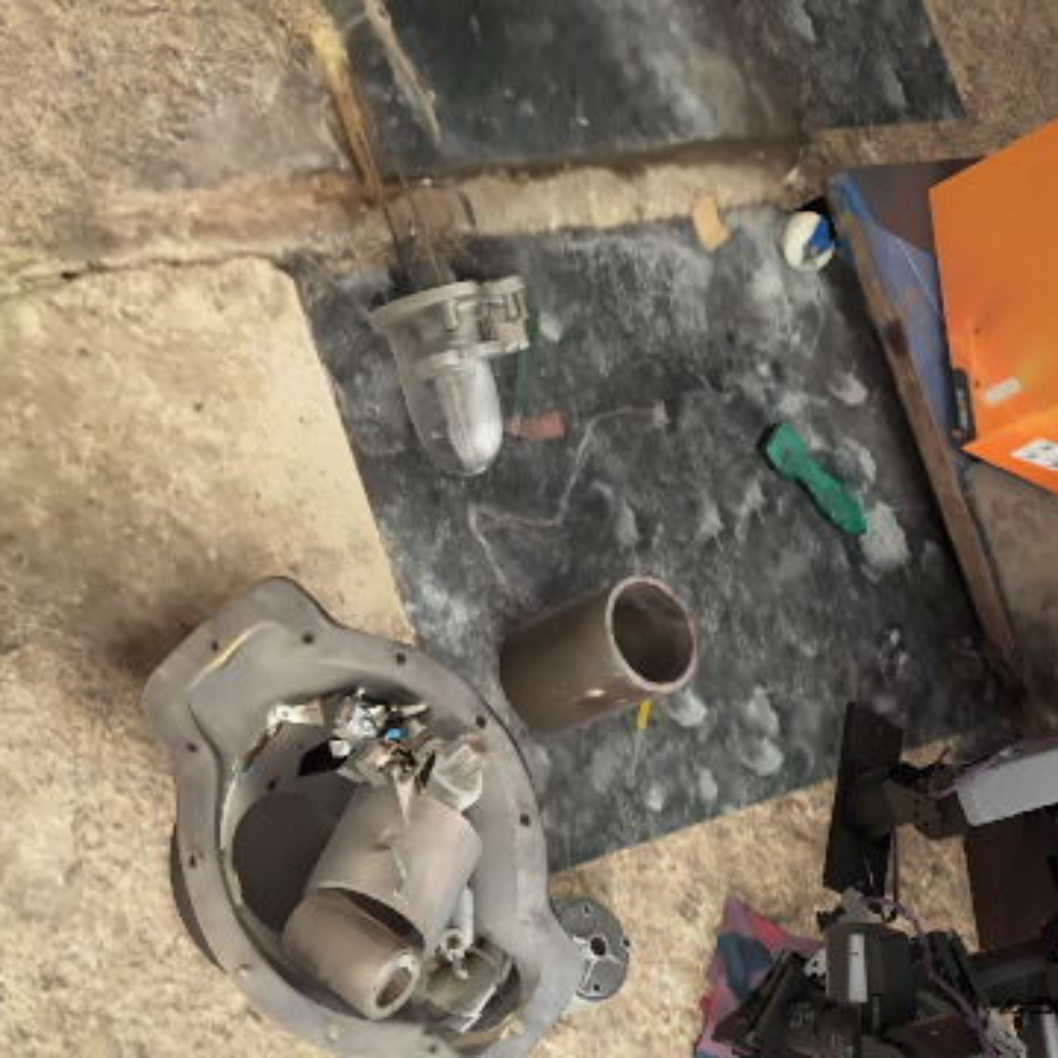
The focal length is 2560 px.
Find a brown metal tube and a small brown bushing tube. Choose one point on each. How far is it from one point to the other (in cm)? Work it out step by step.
Brown metal tube: pixel (624, 636), depth ≈ 240.7 cm
Small brown bushing tube: pixel (327, 938), depth ≈ 202.4 cm
Offset in the image plane ≈ 36.2 cm
Depth offset = 240.7 - 202.4 = 38.3 cm
Distance = √(offset in the image plane² + depth offset²) = √(36.2² + 38.3²) = 52.7 cm
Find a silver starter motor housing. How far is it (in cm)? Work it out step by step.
Position in the image: (448, 398)
Opposite edges: (442, 285), (497, 452)
Span in pixels = √((497 - 442)² + (452 - 285)²) = 176 px
Physical span ≈ 16.5 cm
Distance = focal length · physical span / span in pixels = 2560 · 16.5 / 176 = 240.0 cm
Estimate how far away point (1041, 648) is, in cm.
265.9
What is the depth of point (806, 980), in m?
2.316
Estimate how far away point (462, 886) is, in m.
2.090
